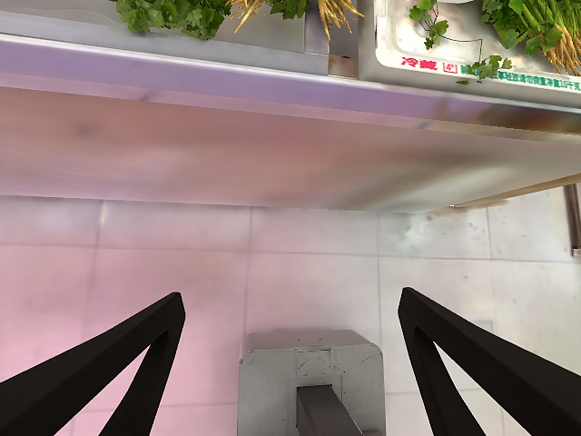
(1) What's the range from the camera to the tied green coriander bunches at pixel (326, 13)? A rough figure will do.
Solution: about 34 cm
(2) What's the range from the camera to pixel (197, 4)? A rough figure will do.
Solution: about 32 cm
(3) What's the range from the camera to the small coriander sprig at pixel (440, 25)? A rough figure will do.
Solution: about 37 cm
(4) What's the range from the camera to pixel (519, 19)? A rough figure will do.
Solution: about 39 cm
